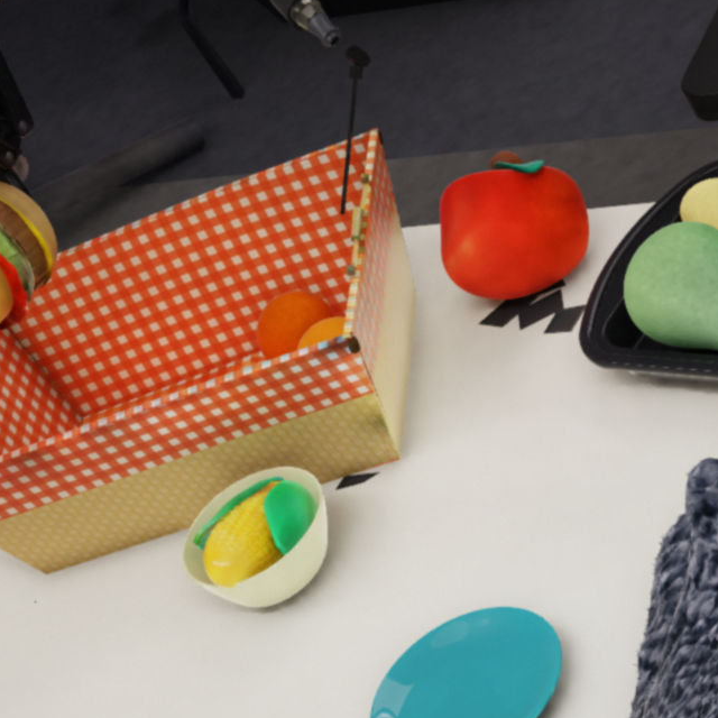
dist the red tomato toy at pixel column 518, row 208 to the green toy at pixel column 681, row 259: 13 cm
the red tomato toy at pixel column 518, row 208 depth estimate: 154 cm
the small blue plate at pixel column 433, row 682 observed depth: 138 cm
